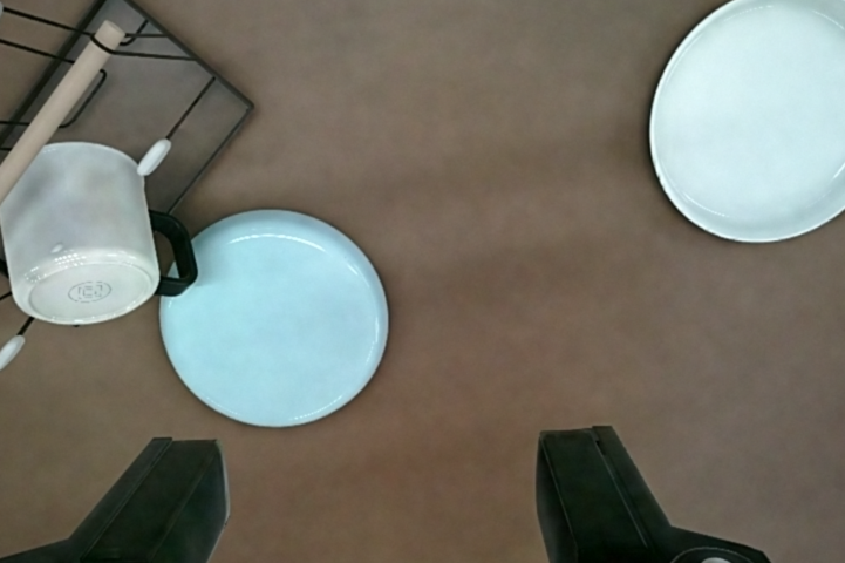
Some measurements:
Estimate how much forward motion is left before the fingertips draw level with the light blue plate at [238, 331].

40.8 centimetres

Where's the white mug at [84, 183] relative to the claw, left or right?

left

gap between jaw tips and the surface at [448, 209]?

43.6 centimetres

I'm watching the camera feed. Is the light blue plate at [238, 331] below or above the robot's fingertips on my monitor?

above

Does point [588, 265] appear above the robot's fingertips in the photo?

yes

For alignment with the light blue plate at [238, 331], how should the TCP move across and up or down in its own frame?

13.7 centimetres left and 9.1 centimetres down

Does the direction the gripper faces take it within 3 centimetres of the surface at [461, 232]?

no

